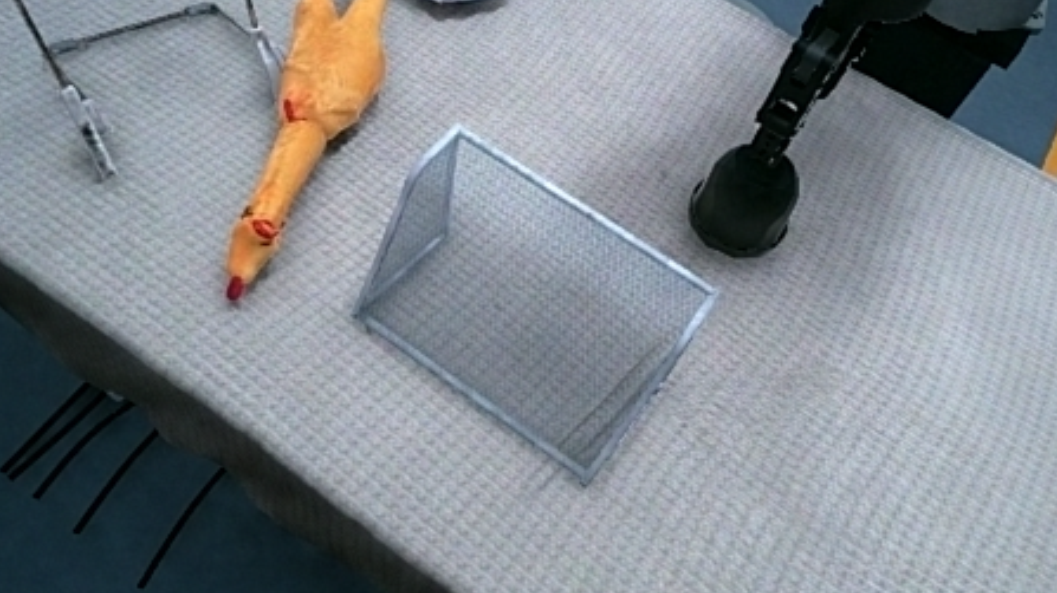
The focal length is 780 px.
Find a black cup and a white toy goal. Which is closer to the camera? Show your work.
Black cup: at (755, 220), depth ≈ 58.9 cm
White toy goal: at (485, 253), depth ≈ 47.3 cm
Compare the depths: 47.3 < 58.9
Closer: white toy goal
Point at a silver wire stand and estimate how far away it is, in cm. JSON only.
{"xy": [273, 62], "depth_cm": 60.6}
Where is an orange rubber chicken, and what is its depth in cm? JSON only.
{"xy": [327, 90], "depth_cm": 58.3}
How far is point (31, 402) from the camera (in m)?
1.193
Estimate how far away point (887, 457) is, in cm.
55.8
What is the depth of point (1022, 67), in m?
2.061
